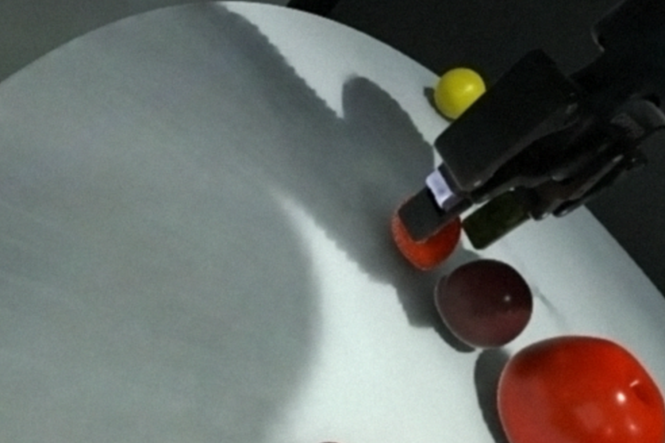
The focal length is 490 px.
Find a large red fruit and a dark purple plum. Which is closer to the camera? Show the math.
Large red fruit: at (618, 428), depth ≈ 22.3 cm
Dark purple plum: at (488, 288), depth ≈ 25.9 cm
Depths: 22.3 < 25.9
Answer: large red fruit
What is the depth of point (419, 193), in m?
0.254
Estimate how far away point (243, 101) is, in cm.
28.3
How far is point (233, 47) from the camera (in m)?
0.312
